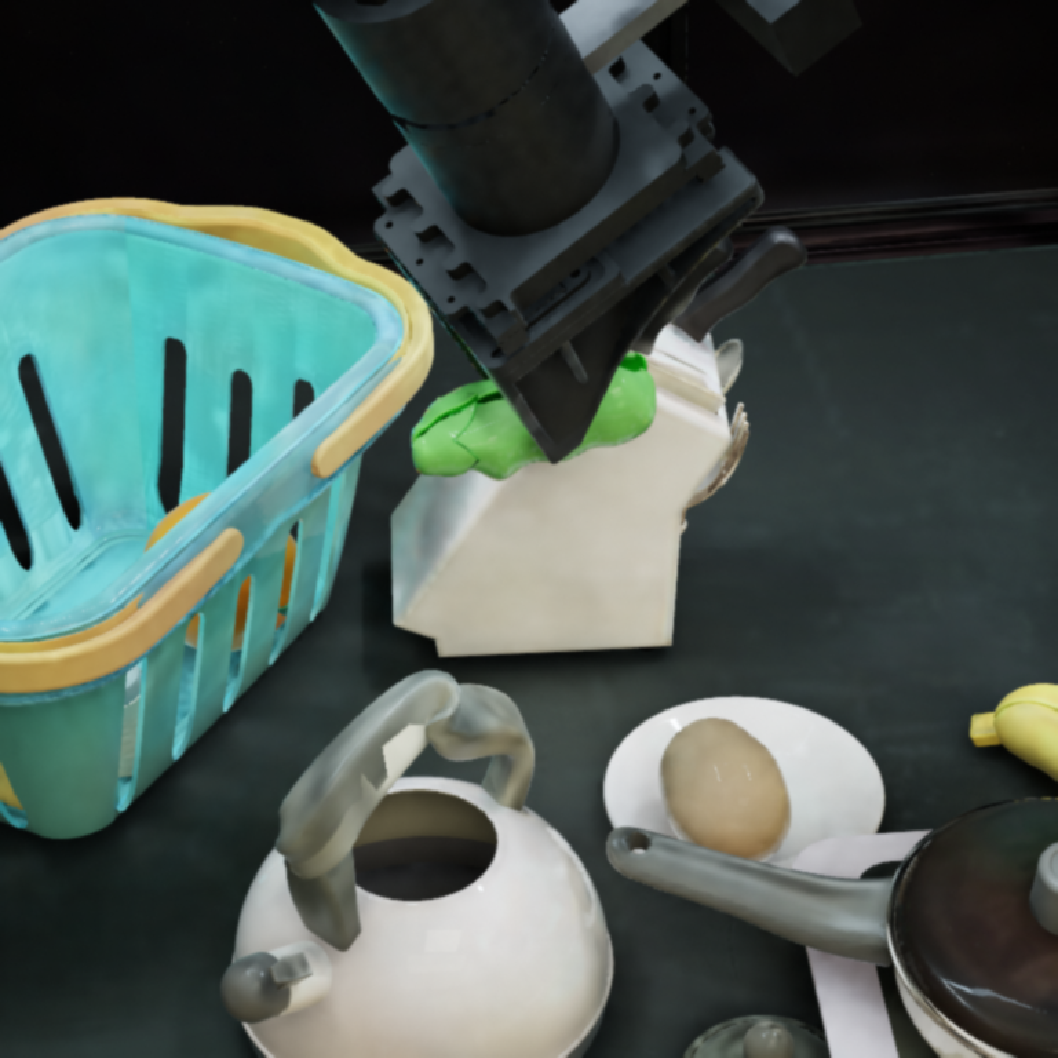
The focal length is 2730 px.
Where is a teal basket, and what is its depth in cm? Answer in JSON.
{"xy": [61, 301], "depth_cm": 107.8}
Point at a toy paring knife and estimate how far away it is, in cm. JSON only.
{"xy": [758, 267], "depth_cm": 101.2}
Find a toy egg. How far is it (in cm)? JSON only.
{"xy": [733, 790], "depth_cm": 92.7}
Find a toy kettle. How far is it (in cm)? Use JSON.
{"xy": [316, 967], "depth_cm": 84.7}
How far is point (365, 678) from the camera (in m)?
1.05
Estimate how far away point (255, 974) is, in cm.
83.1
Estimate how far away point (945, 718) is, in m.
1.02
